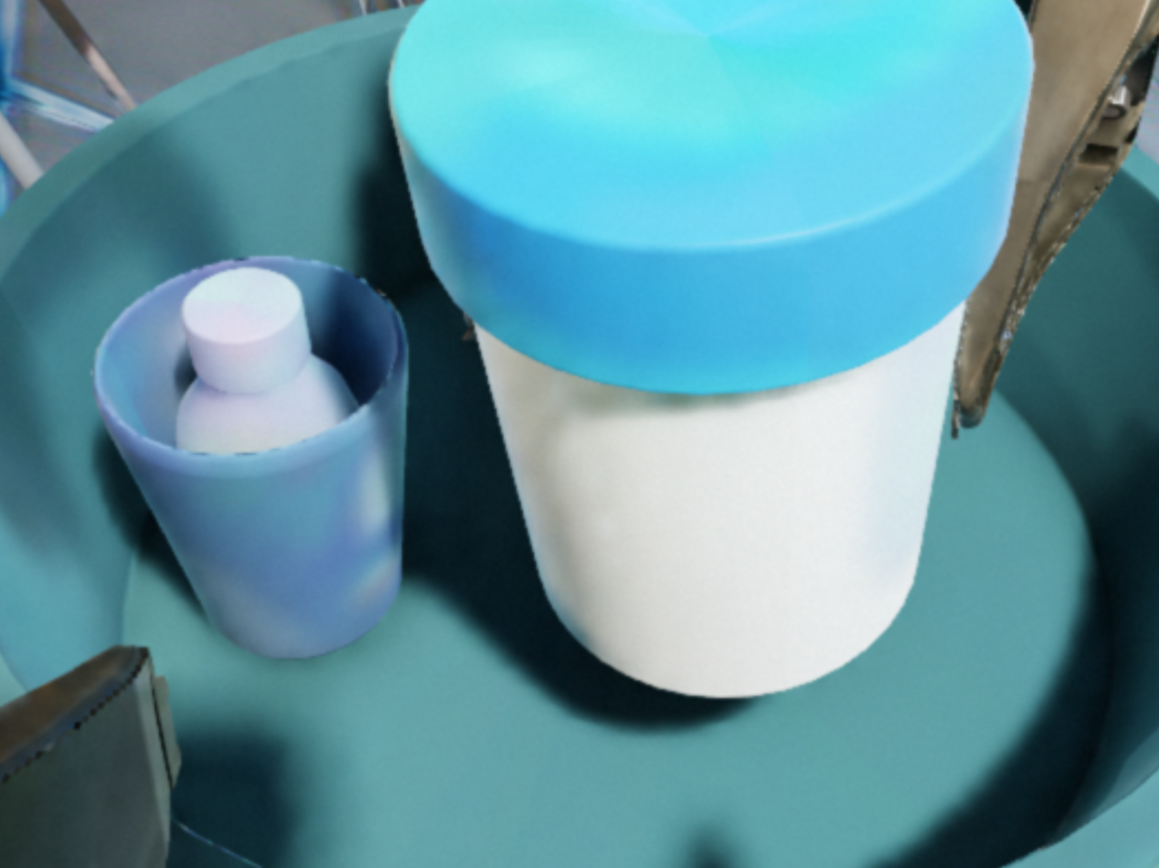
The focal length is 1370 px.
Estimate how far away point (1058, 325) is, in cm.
33.0
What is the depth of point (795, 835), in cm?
26.3
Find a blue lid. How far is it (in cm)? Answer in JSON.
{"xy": [798, 195], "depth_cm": 15.9}
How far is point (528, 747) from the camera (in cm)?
27.5
